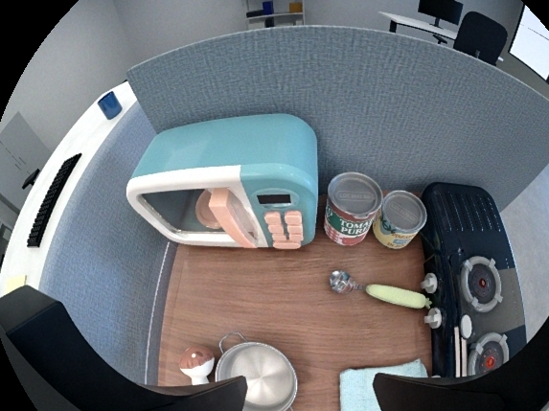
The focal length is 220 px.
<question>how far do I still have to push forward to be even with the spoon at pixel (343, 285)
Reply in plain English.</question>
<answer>It's 0.177 m.</answer>
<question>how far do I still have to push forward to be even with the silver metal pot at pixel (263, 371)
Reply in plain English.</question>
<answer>It's 0.109 m.</answer>
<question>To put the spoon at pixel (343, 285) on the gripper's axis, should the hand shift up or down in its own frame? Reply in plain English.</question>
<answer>For pointing at the spoon at pixel (343, 285), the required vertical shift in the gripper frame is down.</answer>
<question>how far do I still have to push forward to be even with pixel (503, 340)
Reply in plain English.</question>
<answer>It's 0.056 m.</answer>
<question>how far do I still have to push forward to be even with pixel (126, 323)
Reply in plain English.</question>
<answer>It's 0.136 m.</answer>
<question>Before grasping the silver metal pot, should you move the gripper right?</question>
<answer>No</answer>
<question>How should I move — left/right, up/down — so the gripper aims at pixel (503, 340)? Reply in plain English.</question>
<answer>0.262 m right and 0.073 m down to line up with pixel (503, 340).</answer>
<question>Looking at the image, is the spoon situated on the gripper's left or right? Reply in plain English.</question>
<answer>It's right for the spoon.</answer>
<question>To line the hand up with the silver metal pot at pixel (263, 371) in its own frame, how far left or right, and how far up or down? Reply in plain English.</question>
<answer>To line the gripper up with the silver metal pot at pixel (263, 371) in its own frame, it should move 0.053 m left and 0.117 m down.</answer>
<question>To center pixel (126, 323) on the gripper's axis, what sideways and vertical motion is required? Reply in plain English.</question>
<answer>In the end effector's frame, pointing the fingers straight at pixel (126, 323) calls for a shift of 0.288 m left and 0.096 m down.</answer>
